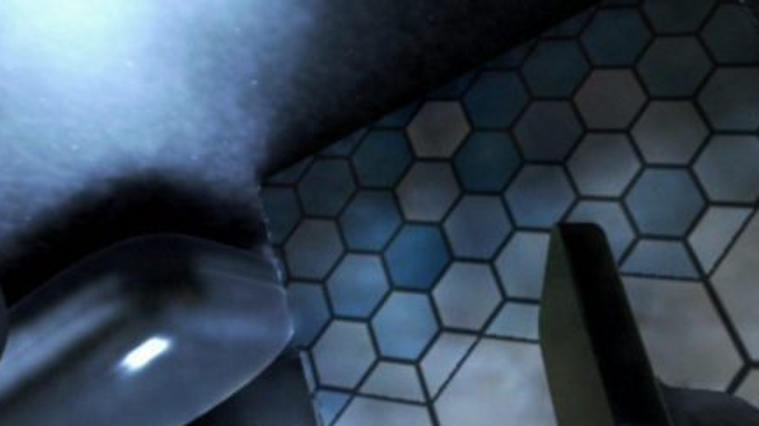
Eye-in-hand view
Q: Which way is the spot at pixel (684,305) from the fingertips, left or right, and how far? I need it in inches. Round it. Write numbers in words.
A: Right three inches.
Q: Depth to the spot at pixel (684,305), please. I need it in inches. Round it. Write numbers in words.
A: Six inches.
